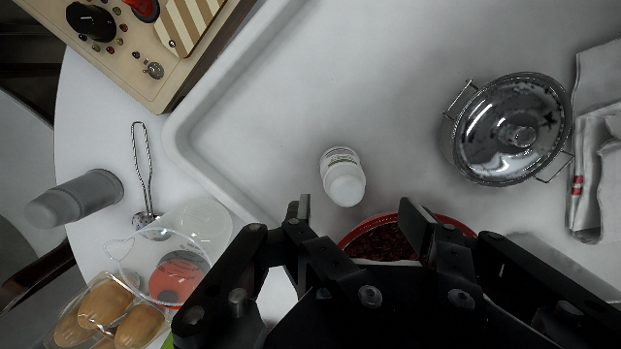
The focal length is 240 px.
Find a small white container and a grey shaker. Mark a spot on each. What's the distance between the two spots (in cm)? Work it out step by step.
Small white container: at (342, 185), depth ≈ 18.7 cm
Grey shaker: at (49, 210), depth ≈ 20.7 cm
Offset in the image plane ≈ 25.3 cm
Depth offset = 20.7 - 18.7 = 2.0 cm
Total distance = √(offset in the image plane² + depth offset²) = √(25.3² + 2.0²) = 25.4 cm
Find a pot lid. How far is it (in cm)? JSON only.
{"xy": [494, 152], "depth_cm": 20.4}
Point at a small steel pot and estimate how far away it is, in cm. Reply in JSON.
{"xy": [462, 101], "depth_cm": 21.3}
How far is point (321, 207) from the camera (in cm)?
27.5
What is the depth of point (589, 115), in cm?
22.6
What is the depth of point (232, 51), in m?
0.199
